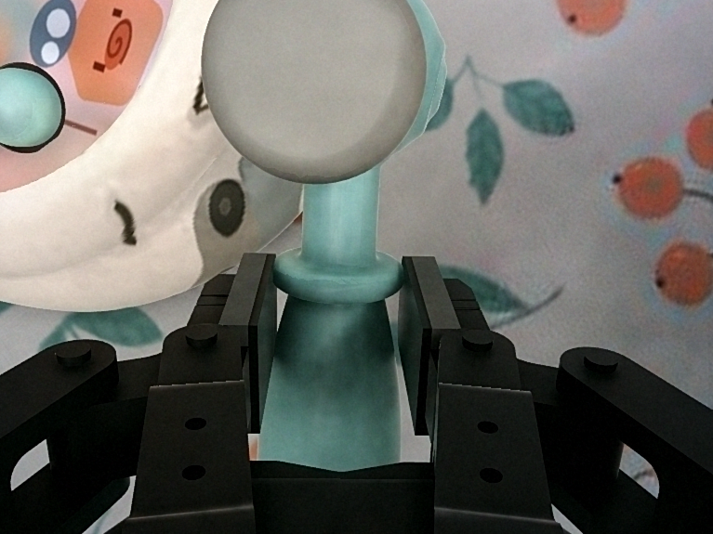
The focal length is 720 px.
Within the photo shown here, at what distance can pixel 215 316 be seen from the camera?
5.24 inches

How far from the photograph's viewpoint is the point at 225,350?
4.38 inches

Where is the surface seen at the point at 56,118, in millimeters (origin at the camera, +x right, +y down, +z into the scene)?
(-86, -43, 205)

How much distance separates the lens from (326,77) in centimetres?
10.7

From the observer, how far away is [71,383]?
10.1 cm

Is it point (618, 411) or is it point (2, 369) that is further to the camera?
point (2, 369)

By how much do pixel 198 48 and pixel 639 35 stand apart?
0.14 meters

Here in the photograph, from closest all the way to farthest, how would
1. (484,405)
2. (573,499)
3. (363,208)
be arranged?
(484,405) < (573,499) < (363,208)

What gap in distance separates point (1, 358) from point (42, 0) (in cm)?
14.1

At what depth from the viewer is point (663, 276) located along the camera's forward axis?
25.1 centimetres

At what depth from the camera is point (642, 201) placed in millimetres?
247

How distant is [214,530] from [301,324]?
0.277 feet

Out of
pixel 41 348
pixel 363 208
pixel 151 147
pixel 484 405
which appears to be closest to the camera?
pixel 484 405

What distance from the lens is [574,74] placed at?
0.792ft

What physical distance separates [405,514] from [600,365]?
44mm

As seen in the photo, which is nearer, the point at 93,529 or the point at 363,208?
the point at 363,208

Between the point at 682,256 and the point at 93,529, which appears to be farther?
the point at 93,529

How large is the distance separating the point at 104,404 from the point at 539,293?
18.2 centimetres

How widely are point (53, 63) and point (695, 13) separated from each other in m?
0.20

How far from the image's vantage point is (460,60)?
0.24 metres

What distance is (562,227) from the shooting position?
25.1 centimetres

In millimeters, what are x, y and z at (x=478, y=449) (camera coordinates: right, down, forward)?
(14, 21, 82)

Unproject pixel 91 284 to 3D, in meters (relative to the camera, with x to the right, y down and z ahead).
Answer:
(-0.086, 0.006, 0.233)
